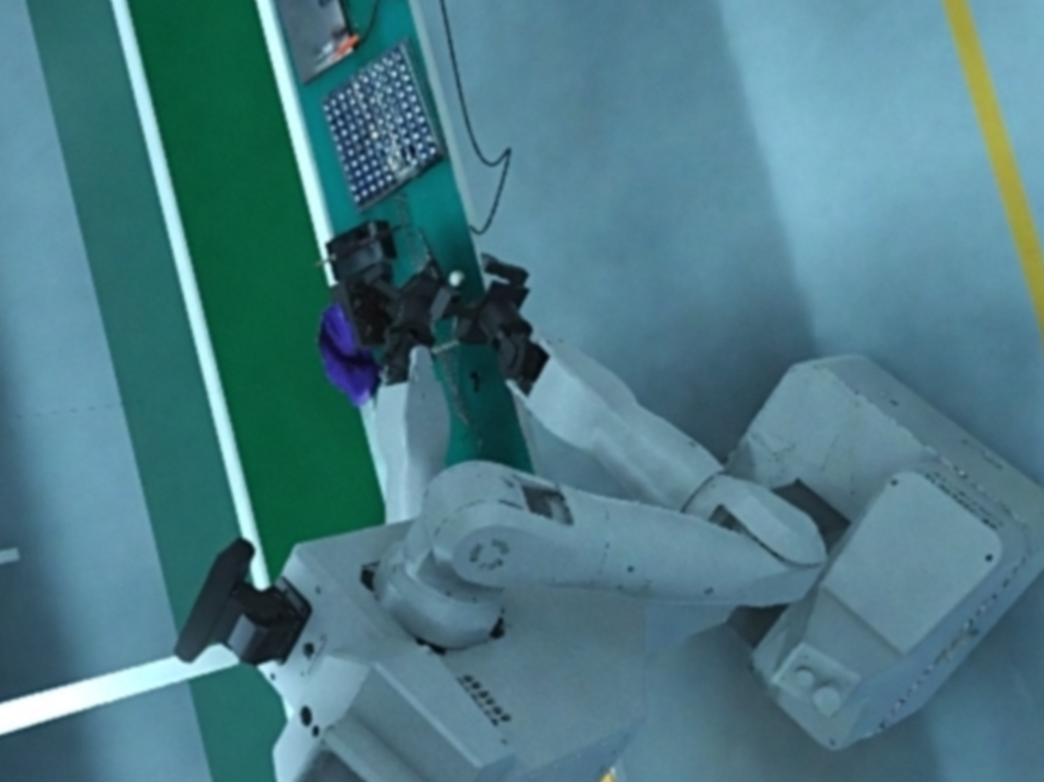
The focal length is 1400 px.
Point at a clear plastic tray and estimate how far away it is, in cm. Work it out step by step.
Pixel: (434, 139)
Edges: (363, 67), (403, 186)
Apparent span = √((403 - 363)² + (186 - 67)²) = 126 px
Physical span ≈ 22.4 cm
Distance from the camera = focal length × physical span / apparent span = 1400 × 22.4 / 126 = 248.9 cm
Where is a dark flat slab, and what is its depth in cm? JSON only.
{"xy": [304, 20], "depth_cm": 251.5}
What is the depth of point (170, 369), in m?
2.914
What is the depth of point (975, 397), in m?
2.492
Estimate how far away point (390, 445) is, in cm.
220.1
